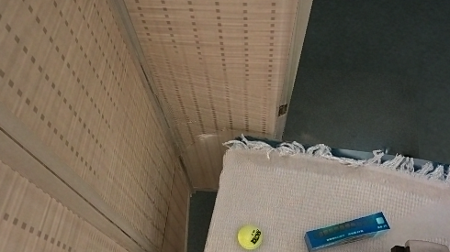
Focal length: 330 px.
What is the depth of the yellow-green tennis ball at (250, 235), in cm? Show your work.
Actual size: about 6.2 cm
Endpoints: (250, 224), (250, 249)
Size in pixels = 249 - 224 = 25 px
Distance from the camera = focal length * actual size / size in pixels = 330 * 6.2 / 25 = 81.8 cm
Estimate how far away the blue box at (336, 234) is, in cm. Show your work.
Actual size: about 21.5 cm
Endpoints: (305, 243), (387, 222)
Size in pixels = sqrt((387 - 305)^2 + (243 - 222)^2) = 85 px
Distance from the camera = focal length * actual size / size in pixels = 330 * 21.5 / 85 = 83.5 cm
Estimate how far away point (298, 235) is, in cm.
90.5
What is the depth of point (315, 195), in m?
0.955
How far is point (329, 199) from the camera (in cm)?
94.7
